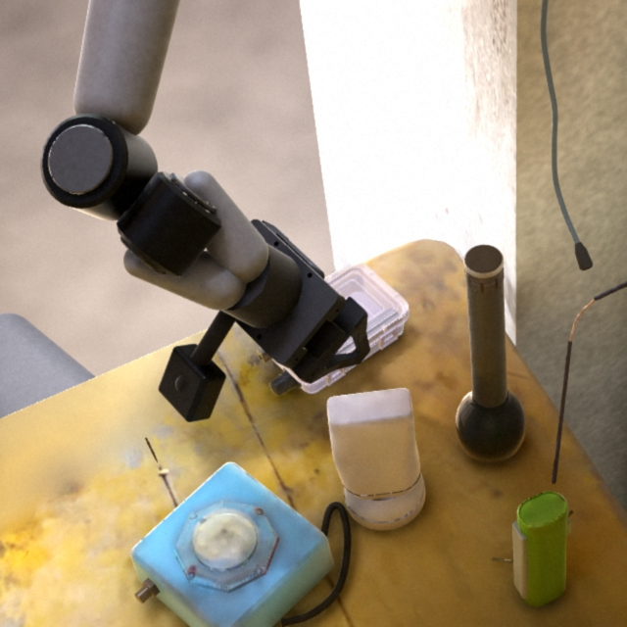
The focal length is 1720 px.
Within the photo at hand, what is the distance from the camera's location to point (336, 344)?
4.011 ft

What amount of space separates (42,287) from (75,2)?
601 millimetres

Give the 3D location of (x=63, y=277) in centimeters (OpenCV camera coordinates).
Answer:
(-35.3, -5.0, 242.4)

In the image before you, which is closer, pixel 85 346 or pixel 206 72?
pixel 85 346

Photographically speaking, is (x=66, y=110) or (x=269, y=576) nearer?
(x=269, y=576)

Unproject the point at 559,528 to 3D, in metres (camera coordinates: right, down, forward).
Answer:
(0.157, 0.137, 1.098)

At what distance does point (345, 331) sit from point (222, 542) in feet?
0.57

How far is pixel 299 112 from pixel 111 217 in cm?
143.2

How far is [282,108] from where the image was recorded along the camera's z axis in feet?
8.48

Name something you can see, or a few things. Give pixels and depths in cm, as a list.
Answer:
- dark grey rod [478,433]: 121.9 cm
- blue square box [204,565]: 116.9 cm
- slim green box [543,544]: 110.3 cm

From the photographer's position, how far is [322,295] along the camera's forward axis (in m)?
1.21

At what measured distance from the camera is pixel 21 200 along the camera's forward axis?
2528 mm

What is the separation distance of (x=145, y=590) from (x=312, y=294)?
23.6 cm

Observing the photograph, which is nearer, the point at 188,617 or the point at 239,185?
the point at 188,617

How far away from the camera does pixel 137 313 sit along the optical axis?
2.37 metres

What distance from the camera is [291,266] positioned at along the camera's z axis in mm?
1212

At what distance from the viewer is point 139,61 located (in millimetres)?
1141

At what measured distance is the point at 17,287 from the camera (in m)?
2.42
